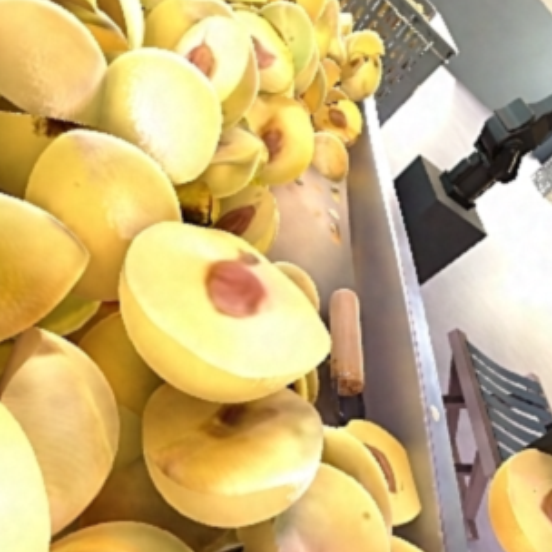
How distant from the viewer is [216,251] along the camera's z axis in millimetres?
166

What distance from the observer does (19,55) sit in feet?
0.562

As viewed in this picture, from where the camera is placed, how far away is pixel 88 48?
0.617 ft

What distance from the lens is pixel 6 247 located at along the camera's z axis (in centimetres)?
11.9

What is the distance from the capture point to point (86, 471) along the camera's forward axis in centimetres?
10.3

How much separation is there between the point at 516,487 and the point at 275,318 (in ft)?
0.476

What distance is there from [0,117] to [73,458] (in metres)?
0.126

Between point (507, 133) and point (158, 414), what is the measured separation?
2.459ft

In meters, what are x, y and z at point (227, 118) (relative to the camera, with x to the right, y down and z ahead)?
(-0.027, -0.083, 0.257)

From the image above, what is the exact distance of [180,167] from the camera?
21.2cm

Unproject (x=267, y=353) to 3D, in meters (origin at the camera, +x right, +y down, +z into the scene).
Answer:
(-0.003, 0.026, 0.134)

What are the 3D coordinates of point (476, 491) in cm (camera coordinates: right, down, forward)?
(37.5, 41.0, 74.8)

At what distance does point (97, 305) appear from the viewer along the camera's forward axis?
19.5 centimetres

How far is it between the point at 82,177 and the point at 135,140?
0.054 metres

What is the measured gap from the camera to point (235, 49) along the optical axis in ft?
0.830

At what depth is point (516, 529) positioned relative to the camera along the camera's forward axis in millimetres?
174
